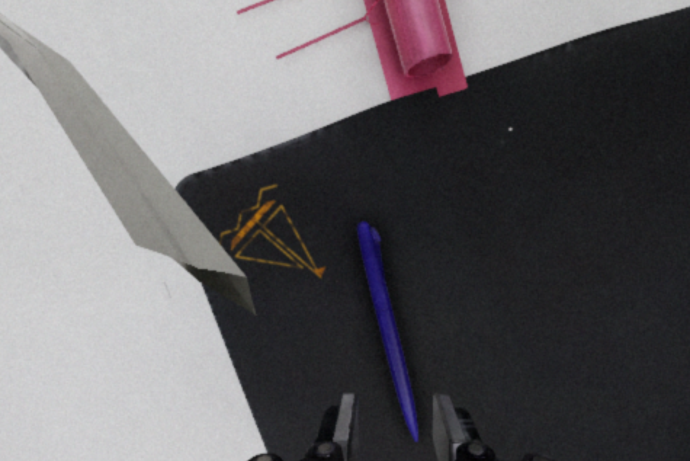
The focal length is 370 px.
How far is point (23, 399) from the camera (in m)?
0.237
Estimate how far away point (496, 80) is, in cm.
21.5
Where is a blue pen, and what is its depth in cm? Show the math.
Position in the image: (369, 239)
Endpoints: (365, 221), (409, 433)
Size in pixels = √((409 − 365)² + (433 − 221)²) = 217 px
Actual size ≈ 13.3 cm
Distance = focal length × actual size / size in pixels = 370 × 13.3 / 217 = 22.7 cm
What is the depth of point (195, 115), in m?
0.218
